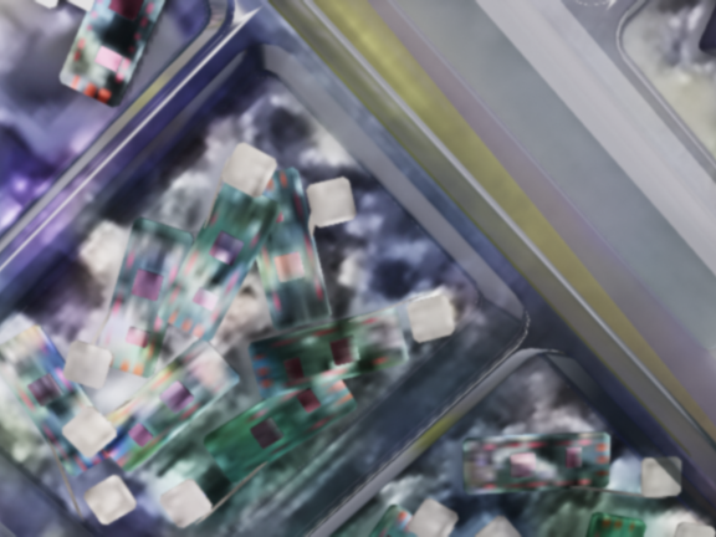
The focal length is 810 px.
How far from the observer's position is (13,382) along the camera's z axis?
147 millimetres

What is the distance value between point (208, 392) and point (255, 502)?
0.026 metres

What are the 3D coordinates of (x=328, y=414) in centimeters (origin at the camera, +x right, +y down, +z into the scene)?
(-0.6, 2.8, 15.4)

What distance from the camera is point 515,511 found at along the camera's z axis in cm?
16.4

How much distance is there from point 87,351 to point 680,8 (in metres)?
0.126

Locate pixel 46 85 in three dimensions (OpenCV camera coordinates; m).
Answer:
(-0.054, -0.032, 0.139)

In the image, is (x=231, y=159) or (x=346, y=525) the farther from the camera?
(x=346, y=525)

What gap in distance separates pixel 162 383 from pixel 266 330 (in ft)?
0.071

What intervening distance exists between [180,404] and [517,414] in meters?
0.065

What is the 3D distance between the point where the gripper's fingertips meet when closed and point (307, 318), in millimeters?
73

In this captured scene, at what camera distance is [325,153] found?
0.145m

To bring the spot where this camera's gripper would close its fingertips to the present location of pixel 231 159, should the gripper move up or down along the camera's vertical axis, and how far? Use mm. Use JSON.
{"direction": "up", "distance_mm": 36}

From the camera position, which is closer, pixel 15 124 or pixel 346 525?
pixel 15 124

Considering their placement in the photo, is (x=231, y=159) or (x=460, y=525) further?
(x=460, y=525)

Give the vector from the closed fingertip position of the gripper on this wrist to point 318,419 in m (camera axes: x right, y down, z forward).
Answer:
(-0.005, 0.011, 0.077)

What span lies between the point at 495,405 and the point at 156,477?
0.067 m

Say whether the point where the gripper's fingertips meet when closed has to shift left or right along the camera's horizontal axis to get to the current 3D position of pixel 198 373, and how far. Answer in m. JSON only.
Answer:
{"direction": "left", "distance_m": 0.027}

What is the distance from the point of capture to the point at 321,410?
0.504 feet

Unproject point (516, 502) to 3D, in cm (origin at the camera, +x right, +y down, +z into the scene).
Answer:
(3.2, 4.7, 16.3)

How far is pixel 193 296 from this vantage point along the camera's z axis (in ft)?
0.474

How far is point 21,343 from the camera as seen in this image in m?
0.146

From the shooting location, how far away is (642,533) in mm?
164

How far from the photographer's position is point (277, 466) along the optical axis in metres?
0.158

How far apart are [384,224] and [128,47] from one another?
55mm

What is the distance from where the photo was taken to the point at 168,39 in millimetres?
139
